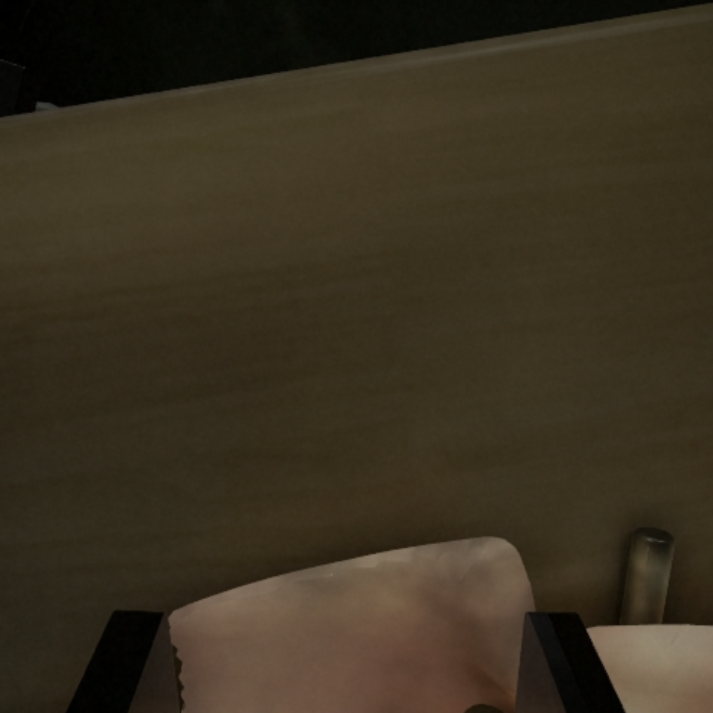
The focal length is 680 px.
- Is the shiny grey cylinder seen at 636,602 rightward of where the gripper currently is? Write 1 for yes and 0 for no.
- 1
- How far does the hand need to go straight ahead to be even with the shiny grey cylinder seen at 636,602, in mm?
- about 43 mm
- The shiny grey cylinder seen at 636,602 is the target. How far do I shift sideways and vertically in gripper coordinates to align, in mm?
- right 66 mm, down 28 mm
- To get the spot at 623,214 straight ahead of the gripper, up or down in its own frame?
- up
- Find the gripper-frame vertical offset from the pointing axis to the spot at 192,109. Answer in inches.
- up 3.1 in
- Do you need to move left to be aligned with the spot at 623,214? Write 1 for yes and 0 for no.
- 0
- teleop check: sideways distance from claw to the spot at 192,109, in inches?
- left 1.2 in
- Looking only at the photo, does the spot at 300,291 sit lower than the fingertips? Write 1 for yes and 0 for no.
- 0
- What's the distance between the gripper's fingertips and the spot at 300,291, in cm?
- about 7.1 cm
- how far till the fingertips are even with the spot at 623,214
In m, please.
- about 0.063 m
